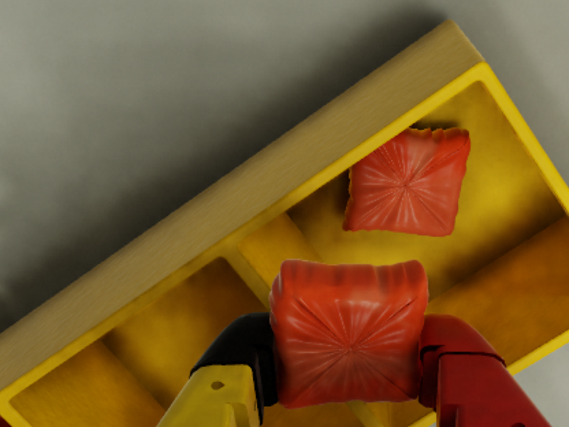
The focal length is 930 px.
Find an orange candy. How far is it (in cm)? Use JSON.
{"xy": [350, 322], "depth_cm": 12.2}
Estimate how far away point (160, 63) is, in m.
0.176
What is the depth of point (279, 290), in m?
0.121
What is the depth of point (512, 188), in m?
0.185
